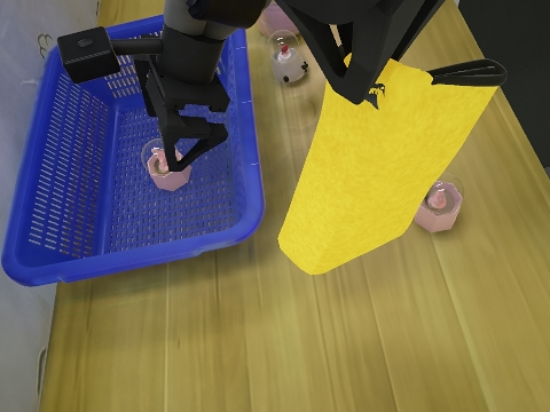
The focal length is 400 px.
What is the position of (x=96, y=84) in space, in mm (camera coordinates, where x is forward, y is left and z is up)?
(572, 247, 170)

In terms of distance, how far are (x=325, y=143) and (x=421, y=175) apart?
2.33 inches

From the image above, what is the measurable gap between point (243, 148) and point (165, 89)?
0.296 ft

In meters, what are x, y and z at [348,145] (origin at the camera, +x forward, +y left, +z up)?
(0.196, -0.036, 0.029)

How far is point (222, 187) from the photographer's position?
0.508 m

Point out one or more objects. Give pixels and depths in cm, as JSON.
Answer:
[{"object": "yellow cloth", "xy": [385, 166], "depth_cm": 19.5}, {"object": "blue plastic basket", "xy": [25, 264], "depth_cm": 39.7}, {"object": "small white snow globe", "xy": [279, 54], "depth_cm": 53.2}]

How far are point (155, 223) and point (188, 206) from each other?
0.045 meters

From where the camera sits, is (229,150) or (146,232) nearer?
(146,232)

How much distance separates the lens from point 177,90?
0.376 meters

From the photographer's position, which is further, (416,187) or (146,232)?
(146,232)

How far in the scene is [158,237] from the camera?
1.606ft

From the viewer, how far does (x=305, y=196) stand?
24.6 centimetres

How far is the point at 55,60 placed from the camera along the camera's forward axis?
0.529 meters

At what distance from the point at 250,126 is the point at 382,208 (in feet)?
0.719

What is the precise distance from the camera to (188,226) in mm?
489

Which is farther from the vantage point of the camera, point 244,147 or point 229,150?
point 229,150

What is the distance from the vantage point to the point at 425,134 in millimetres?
184

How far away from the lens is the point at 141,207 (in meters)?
0.514
